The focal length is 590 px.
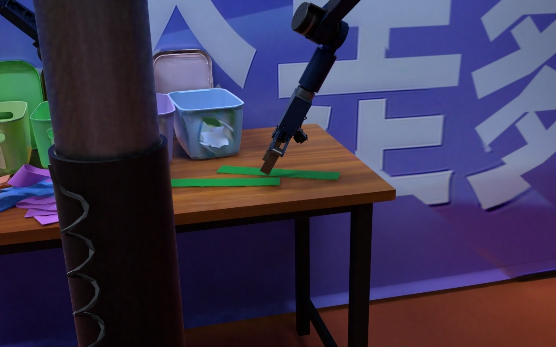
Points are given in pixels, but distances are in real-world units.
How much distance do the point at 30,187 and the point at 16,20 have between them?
1.162 feet

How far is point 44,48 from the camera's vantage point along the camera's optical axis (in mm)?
717

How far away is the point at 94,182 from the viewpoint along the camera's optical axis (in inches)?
29.27

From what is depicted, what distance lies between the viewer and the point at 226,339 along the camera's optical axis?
2.004 metres

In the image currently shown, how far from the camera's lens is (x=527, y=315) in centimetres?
210.1

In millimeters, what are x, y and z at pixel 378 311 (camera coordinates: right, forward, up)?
(366, 2144, -503)

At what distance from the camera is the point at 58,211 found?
0.794 metres

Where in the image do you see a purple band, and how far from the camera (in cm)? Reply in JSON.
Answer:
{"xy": [22, 180], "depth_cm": 127.6}

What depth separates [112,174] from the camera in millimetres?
743

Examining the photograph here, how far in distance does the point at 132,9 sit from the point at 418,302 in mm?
1776

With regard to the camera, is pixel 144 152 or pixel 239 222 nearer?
pixel 144 152

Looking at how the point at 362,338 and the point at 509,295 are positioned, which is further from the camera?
the point at 509,295

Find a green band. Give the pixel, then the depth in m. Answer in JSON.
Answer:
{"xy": [247, 181], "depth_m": 1.358}

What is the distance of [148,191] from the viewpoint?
2.549 feet

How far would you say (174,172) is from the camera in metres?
1.435

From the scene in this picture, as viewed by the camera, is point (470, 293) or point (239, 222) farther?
point (470, 293)

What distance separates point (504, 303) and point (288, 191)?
4.179 ft

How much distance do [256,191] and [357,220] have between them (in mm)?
245

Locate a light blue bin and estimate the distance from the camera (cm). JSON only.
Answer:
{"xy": [210, 130], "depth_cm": 149.7}

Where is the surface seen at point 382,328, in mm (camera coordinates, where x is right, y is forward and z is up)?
(362, 2042, -539)
